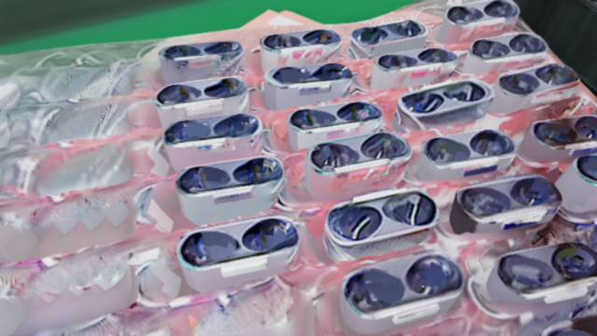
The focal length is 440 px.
Which would the camera see as farther away: point <422, 141> or point <151, 3>?
Farther: point <151, 3>
What is the distance between point <539, 5> and point <151, 3>, measured point to point?
Just about 385 mm.
When you look at this photo, can you tell me which of the two, point <528, 155> or point <137, 310>, is positioned farther away from the camera that took it?
It's point <528, 155>.
point <110, 170> vs point <539, 5>, which is further away
Point <539, 5> sits farther back.
How much distance separates the camera from point <178, 46>?
I'd say 296 mm.
How far is it from point <137, 310> over to point <178, 46>?
They're about 182 mm apart.
